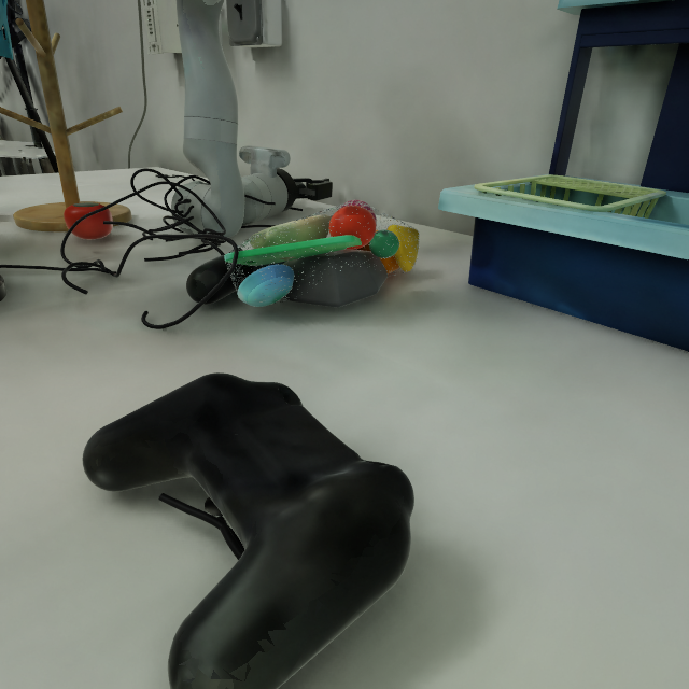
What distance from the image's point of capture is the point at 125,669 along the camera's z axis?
0.18 metres

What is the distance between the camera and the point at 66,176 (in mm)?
759

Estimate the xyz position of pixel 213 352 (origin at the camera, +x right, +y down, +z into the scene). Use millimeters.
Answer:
(-104, 6, 404)

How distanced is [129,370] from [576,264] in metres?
0.41

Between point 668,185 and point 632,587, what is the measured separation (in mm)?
537

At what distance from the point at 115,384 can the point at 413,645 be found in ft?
0.86

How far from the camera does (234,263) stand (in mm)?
431

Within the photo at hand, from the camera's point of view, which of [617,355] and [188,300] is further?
[188,300]

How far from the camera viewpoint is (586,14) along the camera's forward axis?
57.9 centimetres

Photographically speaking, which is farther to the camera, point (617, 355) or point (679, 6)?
point (679, 6)

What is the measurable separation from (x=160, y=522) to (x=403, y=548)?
123 mm

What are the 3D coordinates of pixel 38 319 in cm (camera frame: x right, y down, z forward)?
(-27.2, -2.2, 45.0)

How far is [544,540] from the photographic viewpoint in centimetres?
24.0

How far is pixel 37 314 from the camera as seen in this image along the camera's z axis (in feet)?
1.50

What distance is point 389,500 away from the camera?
0.19 metres

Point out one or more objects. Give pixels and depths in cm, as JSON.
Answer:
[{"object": "wooden stand", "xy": [30, 222], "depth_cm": 72.2}, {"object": "black game controller", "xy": [293, 577], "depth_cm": 16.7}, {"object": "dish rack insert", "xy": [601, 187], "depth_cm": 56.9}]

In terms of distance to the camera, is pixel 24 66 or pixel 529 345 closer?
pixel 529 345

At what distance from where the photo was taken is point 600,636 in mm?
198
